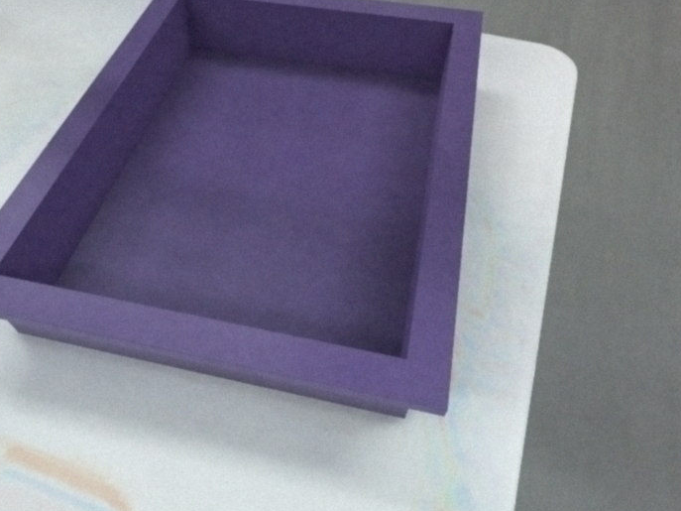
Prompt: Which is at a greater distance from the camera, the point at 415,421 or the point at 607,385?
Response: The more distant is the point at 607,385.

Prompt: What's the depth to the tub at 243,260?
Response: I'd estimate 37.4 cm.

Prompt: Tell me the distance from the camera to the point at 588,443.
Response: Approximately 107.9 cm.

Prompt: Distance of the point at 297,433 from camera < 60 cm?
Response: yes

